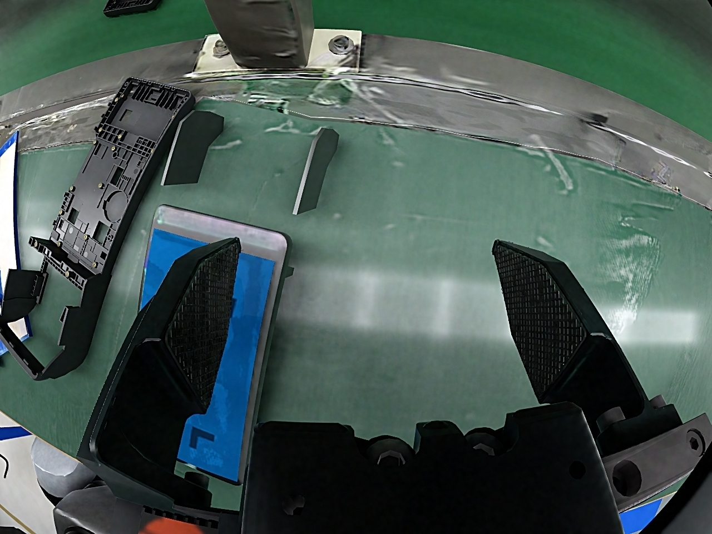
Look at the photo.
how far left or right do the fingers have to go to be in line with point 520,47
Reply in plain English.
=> Maybe 12.9 centimetres to the right.
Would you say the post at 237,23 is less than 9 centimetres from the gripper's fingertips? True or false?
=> false
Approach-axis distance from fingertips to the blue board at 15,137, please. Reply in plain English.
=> About 15.6 centimetres, forward only.
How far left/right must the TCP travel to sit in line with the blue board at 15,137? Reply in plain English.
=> Close to 34.1 centimetres to the left.
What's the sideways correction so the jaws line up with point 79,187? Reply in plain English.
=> Something like 20.5 centimetres to the left.
